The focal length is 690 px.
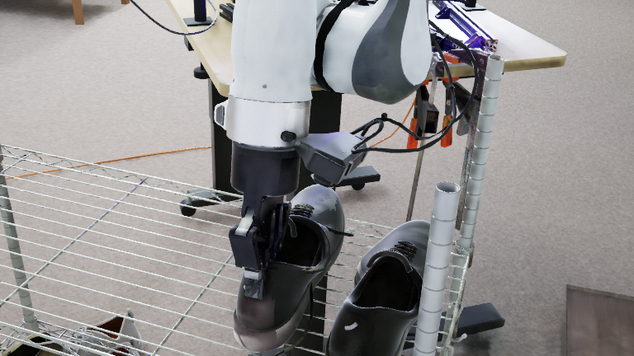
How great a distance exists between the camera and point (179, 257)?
6.493 ft

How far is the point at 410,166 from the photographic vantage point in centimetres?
251.9

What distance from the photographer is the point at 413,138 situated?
1.278 meters

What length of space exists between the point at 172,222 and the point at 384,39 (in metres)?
1.567

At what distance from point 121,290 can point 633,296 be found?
140.0 cm

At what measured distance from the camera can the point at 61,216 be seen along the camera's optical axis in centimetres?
214.8

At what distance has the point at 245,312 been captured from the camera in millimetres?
792

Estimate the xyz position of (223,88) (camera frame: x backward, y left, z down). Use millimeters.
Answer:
(-1115, 152, -146)

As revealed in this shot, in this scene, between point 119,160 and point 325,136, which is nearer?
point 325,136

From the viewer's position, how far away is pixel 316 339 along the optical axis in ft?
5.019

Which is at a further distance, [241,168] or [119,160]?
[119,160]

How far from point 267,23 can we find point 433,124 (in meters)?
0.570

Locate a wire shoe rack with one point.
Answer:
(19, 274)

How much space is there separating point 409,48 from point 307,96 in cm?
11.4

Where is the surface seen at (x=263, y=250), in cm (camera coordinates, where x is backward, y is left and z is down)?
(-74.9, 5.8, 8.0)

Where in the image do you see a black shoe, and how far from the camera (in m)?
(254,328), 0.795 m

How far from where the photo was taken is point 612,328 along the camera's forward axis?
5.856 ft

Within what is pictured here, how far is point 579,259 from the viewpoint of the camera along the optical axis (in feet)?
6.686

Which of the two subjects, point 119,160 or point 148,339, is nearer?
point 148,339
